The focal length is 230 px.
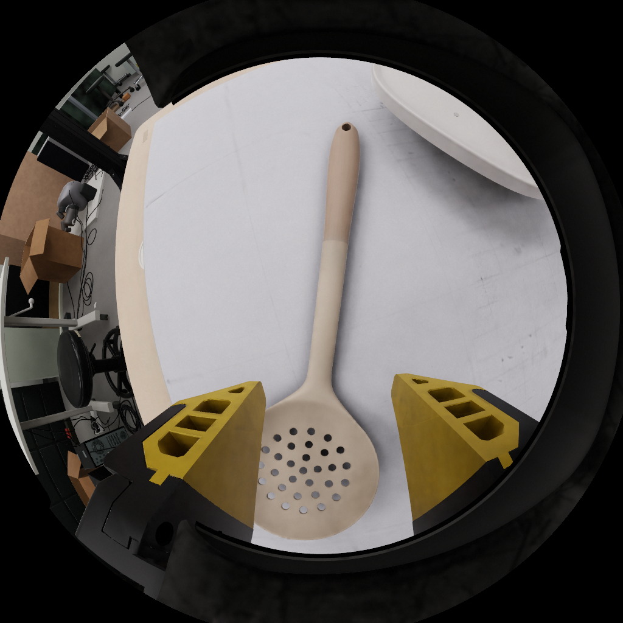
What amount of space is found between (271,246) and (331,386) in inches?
4.43

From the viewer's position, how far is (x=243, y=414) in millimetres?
70

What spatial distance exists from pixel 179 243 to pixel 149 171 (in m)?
0.149

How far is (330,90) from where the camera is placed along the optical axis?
16.9cm

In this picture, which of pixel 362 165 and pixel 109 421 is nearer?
pixel 362 165

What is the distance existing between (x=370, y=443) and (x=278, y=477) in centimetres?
7.3

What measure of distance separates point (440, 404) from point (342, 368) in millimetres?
98

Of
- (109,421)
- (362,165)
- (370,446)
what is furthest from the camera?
(109,421)

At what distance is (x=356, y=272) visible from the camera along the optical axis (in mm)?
156

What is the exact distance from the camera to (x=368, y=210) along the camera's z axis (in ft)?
0.514

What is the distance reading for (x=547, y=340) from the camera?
124 millimetres

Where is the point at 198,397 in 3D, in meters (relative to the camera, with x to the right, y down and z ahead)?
(-0.042, 0.032, 0.073)

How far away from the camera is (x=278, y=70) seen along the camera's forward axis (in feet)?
0.607

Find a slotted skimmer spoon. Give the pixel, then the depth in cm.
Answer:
(342, 191), 14.3 cm

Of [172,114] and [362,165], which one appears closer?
[362,165]

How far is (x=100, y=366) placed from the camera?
0.617 m

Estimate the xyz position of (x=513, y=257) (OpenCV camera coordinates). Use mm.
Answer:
(172, -46, 135)

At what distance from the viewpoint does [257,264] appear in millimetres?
168
